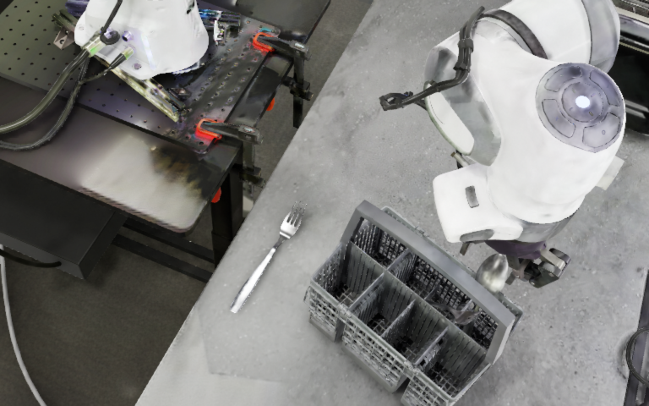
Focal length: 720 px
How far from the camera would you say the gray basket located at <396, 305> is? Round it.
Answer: 91 centimeters.
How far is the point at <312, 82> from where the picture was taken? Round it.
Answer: 246 centimeters.
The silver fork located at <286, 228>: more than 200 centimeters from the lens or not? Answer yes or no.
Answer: No.
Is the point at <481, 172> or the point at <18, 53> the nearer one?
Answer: The point at <481, 172>.
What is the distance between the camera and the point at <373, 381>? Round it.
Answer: 92 centimeters.
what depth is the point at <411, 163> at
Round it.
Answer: 111 centimeters.
